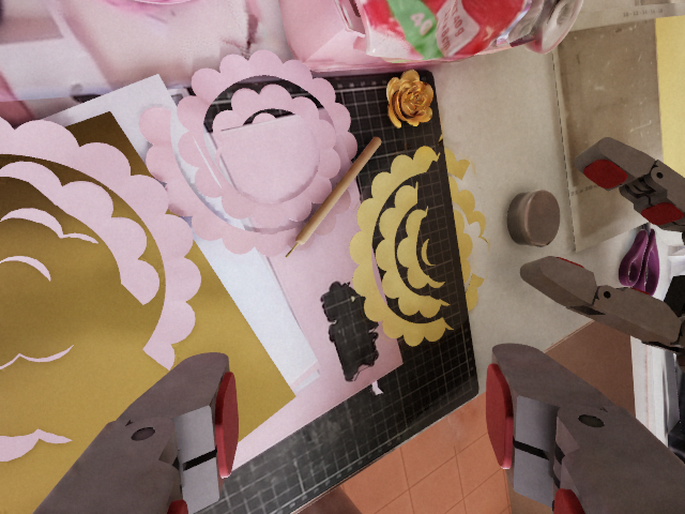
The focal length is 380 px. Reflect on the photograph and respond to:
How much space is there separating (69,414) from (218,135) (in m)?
0.180

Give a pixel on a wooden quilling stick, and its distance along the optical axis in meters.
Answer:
(315, 221), 0.266 meters

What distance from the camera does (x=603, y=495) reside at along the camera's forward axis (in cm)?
7.8

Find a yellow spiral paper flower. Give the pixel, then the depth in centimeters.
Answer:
[366,285], 30.0 centimeters

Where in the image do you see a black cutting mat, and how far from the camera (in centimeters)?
[408,389], 33.3 centimeters

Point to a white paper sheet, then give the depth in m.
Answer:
(292, 354), 0.273 m

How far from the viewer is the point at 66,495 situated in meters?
0.083

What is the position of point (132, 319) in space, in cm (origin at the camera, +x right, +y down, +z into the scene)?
(-12.2, 3.6, 22.0)

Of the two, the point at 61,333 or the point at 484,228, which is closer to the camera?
the point at 61,333

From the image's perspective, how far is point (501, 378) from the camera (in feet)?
0.439

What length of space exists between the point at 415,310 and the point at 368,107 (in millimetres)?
170

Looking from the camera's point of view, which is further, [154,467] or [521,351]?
[521,351]

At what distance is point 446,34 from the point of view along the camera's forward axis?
0.210 metres

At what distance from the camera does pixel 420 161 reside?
1.048 feet

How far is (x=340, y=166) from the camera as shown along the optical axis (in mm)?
281

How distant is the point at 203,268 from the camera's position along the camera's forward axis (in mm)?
237

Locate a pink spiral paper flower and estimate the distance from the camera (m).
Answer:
(179, 280), 0.229 m

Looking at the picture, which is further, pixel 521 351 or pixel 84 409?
pixel 84 409

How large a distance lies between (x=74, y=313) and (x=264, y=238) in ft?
0.375

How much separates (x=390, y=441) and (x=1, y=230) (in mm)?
305

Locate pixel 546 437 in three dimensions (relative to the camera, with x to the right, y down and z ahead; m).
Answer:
(0.062, 0.055, 0.116)

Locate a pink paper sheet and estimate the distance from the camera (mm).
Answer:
[300,271], 272 mm

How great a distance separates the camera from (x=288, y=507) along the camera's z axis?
11.20 inches
